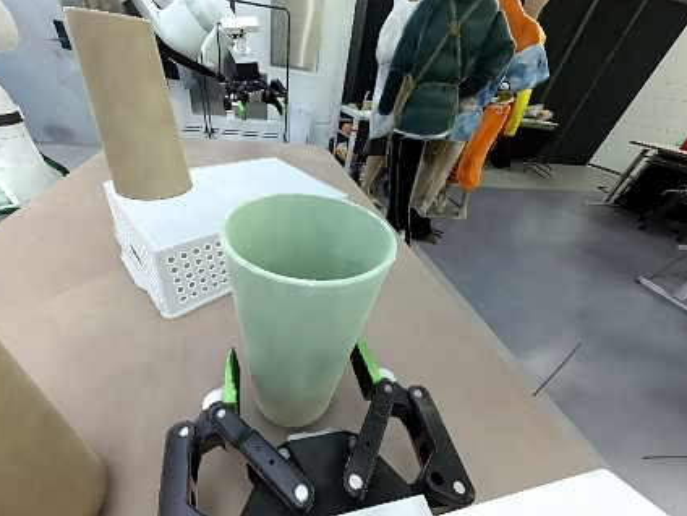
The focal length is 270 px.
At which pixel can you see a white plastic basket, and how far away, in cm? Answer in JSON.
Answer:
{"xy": [226, 184], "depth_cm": 36.3}

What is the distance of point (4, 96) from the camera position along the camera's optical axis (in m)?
0.487

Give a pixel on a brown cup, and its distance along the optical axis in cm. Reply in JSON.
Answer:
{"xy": [156, 164], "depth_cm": 27.5}

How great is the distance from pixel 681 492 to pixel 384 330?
167.4 cm

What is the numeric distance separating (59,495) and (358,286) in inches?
6.72

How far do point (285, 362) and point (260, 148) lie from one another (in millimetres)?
795

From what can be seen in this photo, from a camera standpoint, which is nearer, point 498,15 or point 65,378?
point 65,378

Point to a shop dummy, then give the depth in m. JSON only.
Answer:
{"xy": [449, 57], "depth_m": 1.577}

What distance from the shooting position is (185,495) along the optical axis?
0.102m

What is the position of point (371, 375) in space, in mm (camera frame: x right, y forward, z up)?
(17, 175, -79)

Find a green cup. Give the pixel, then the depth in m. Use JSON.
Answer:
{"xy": [285, 284], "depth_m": 0.098}

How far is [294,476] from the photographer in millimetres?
114

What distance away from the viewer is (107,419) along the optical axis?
6.82 inches

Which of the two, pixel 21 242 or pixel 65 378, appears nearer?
pixel 65 378

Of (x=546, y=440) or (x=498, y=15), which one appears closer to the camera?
(x=546, y=440)

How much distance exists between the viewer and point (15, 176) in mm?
522

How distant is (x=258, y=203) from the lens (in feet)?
0.498

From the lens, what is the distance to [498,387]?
10.52 inches

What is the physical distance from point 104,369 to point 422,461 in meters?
0.255

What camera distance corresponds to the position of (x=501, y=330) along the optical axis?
1663mm

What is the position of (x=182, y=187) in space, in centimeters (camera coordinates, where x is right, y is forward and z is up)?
(-20.0, 30.9, 8.5)
